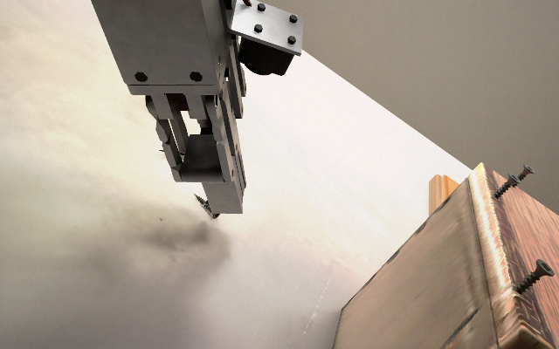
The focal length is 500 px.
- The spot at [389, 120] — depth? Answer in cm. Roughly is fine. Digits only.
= 78
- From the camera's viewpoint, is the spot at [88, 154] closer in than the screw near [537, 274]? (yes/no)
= no
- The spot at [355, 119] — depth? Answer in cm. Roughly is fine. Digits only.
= 69
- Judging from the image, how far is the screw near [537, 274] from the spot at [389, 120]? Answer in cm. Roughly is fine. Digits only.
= 62
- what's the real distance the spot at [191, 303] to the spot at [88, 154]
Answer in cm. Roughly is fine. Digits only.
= 13
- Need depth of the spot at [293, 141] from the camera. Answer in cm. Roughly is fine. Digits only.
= 53
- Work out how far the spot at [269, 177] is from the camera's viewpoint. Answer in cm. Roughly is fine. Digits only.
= 45
